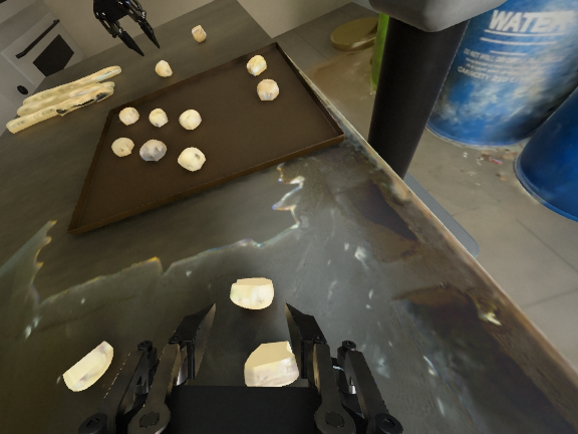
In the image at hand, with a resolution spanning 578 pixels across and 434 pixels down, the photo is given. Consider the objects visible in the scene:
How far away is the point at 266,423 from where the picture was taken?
6.9 cm

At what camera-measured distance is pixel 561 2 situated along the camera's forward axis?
96.8 cm

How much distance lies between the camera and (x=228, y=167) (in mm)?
346

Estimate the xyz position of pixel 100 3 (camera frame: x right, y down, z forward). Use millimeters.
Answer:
(-407, -458, 412)

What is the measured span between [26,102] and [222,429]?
121.8 cm

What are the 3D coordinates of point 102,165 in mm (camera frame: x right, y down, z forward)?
(-392, -110, 404)

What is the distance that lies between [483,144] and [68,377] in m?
1.91

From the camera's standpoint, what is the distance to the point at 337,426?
0.211 ft

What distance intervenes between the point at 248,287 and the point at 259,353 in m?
0.05

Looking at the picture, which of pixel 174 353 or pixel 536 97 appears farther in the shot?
pixel 536 97

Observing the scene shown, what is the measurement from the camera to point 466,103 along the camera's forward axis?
136.0 cm

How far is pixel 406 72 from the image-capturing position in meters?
0.49

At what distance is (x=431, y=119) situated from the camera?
1.58m

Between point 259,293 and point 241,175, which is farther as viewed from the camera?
point 241,175

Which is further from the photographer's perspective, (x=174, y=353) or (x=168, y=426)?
(x=174, y=353)

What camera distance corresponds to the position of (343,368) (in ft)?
0.34

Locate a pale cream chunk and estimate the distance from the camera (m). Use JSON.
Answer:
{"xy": [256, 298], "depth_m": 0.201}

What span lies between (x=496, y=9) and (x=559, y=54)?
0.30m
